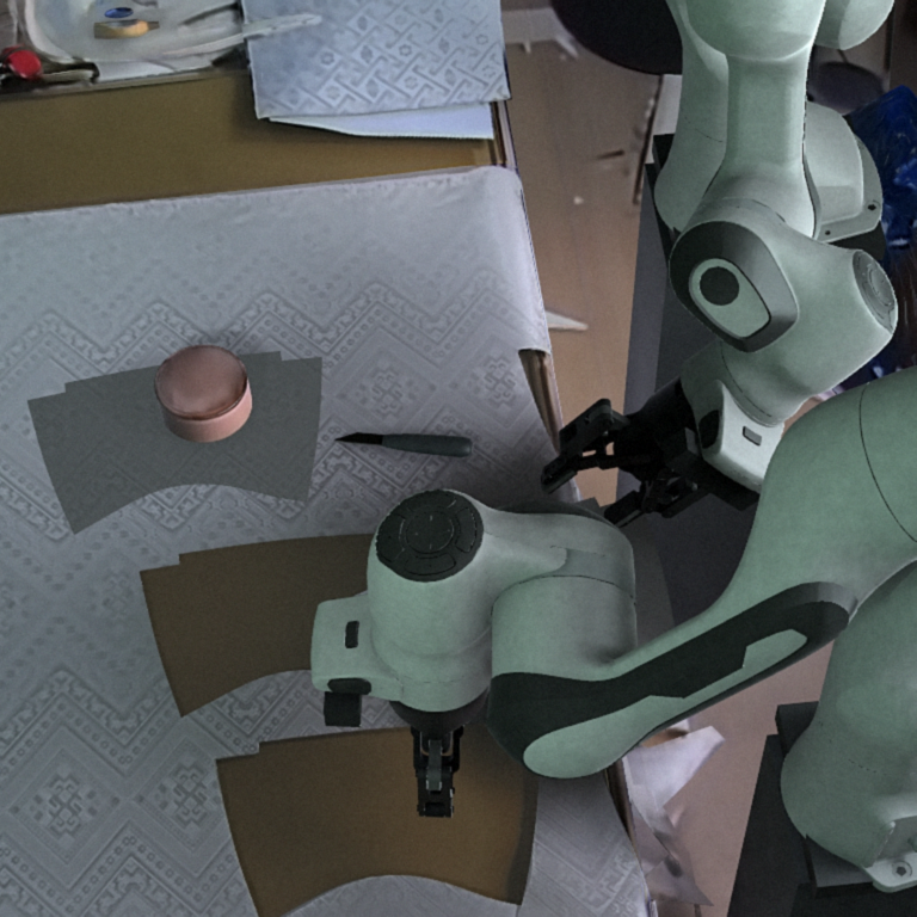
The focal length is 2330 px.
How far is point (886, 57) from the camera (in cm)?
353.2
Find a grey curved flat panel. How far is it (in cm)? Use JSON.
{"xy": [94, 429], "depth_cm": 225.5}
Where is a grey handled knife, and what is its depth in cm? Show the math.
Location: (419, 439)
Edge pixels: (342, 437), (472, 447)
Apparent size = sqrt((472 - 342)**2 + (447 - 437)**2) = 130 px
Real size ~ 12.6 cm
Distance = focal length * real size / apparent size = 2330 * 12.6 / 130 = 225.8 cm
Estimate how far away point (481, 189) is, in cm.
239.6
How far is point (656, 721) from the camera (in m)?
1.481
